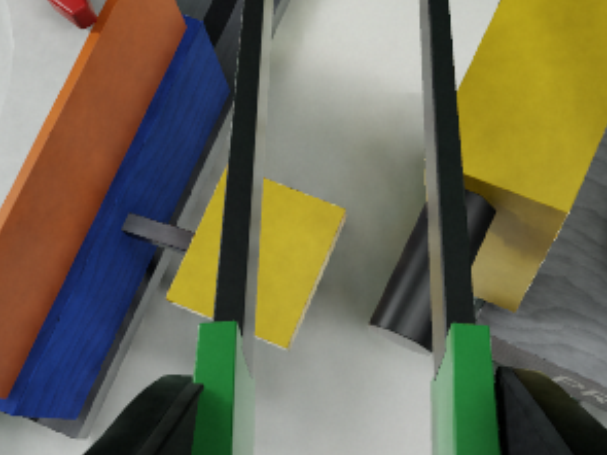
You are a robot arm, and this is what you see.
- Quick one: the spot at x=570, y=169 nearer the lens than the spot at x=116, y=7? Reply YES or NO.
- YES
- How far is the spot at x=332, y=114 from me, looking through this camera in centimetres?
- 29.8 centimetres
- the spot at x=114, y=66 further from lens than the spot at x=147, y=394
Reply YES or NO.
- YES
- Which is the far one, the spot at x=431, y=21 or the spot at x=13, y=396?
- the spot at x=13, y=396
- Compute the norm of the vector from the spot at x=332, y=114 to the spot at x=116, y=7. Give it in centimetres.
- 11.5 centimetres
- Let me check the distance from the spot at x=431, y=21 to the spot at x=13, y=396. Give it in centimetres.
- 17.3 centimetres
